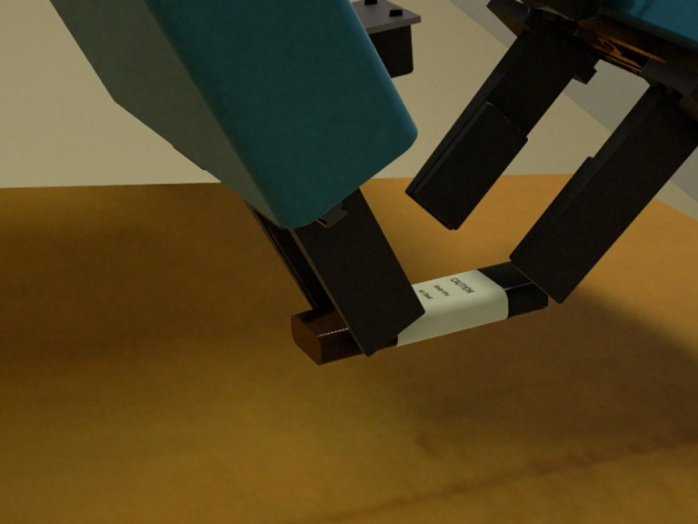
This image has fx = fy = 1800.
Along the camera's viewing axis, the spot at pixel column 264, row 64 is 45.4 centimeters out.
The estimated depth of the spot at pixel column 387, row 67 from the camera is 54.2 centimeters.
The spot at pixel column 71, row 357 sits 72.2 centimeters from the camera.
